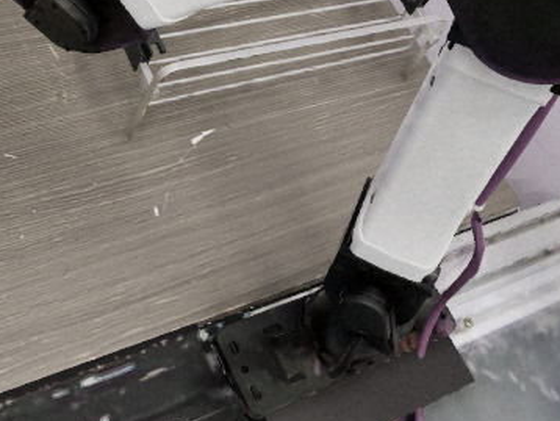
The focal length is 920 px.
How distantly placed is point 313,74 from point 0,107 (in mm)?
302

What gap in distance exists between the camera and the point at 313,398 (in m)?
0.689

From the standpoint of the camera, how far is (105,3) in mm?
488

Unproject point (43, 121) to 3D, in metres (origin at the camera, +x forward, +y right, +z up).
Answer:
(0.738, -0.195, 0.073)

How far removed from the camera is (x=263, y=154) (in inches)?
31.83

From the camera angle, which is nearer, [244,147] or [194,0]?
[194,0]

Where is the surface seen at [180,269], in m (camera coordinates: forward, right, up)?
(0.724, -0.078, -0.046)

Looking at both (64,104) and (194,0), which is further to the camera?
(64,104)

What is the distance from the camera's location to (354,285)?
0.604m

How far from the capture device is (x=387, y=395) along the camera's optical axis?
715 mm

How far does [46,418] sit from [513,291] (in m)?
0.425

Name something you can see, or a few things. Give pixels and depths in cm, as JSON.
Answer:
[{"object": "metal dish rack", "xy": [149, 83], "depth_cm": 70.9}]

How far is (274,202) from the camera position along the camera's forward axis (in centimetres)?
78.9

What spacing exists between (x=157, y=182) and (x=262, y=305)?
13.2cm

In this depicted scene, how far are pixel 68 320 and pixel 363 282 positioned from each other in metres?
0.220

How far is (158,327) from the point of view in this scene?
69.5 centimetres

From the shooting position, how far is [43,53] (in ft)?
2.522
